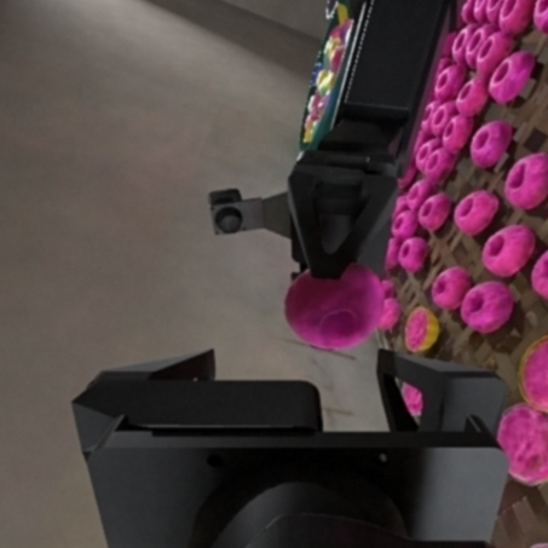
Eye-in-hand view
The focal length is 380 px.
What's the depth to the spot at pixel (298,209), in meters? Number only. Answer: 0.225
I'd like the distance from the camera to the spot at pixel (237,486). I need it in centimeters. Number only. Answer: 8.5
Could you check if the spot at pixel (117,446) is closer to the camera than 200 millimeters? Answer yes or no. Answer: yes
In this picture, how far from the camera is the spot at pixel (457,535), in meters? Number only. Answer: 0.092
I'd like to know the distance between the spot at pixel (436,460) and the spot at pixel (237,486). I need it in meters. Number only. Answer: 0.048
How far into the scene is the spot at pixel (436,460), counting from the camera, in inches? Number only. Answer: 3.4
